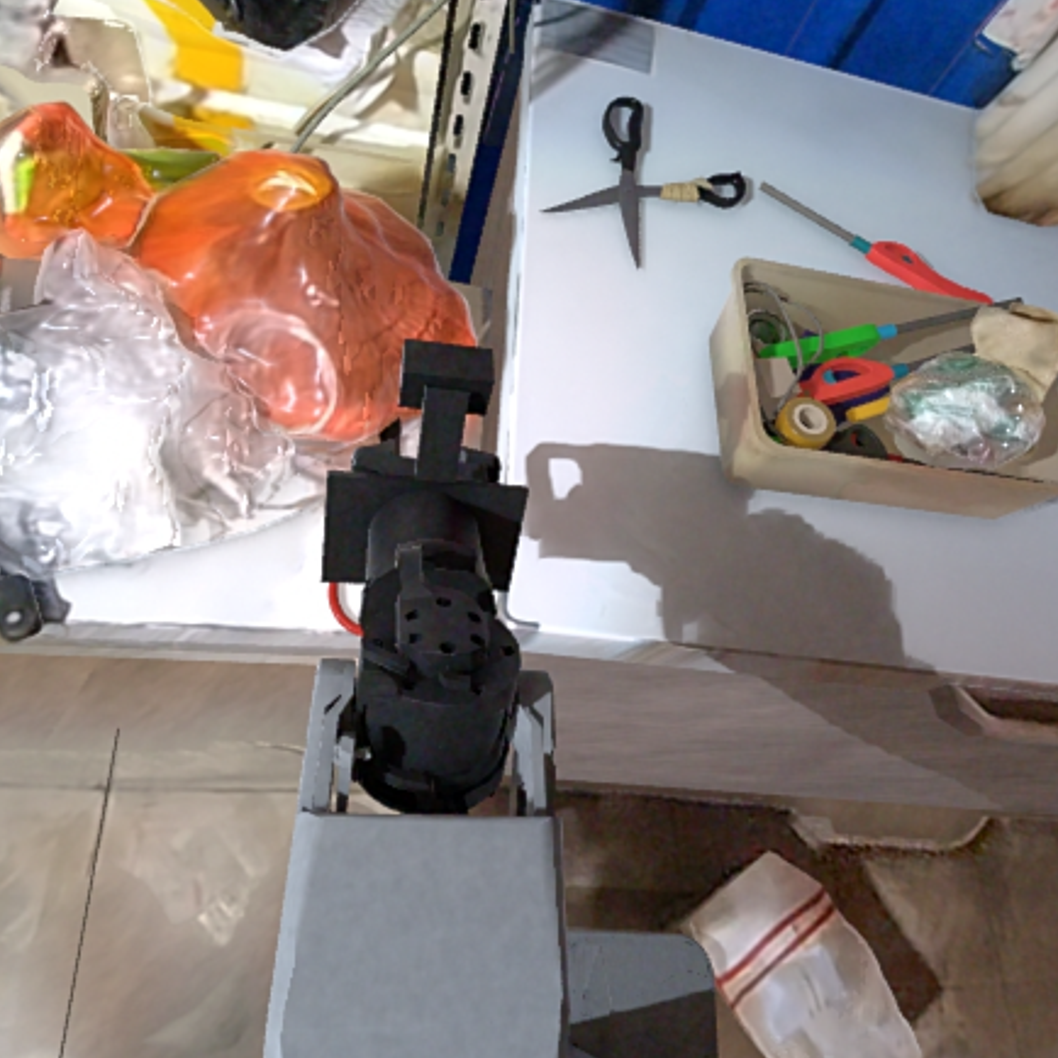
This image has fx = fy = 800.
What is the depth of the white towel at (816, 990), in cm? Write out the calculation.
Actual span ~ 21.0 cm
Endpoints: (748, 1034), (873, 955)
Span in pixels = sqrt((873 - 748)**2 + (1034 - 955)**2) = 148 px
Depth = focal length * actual span / span in pixels = 800 * 21.0 / 148 = 113.5 cm
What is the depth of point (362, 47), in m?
0.66
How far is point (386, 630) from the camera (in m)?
0.31
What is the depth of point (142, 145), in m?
0.70
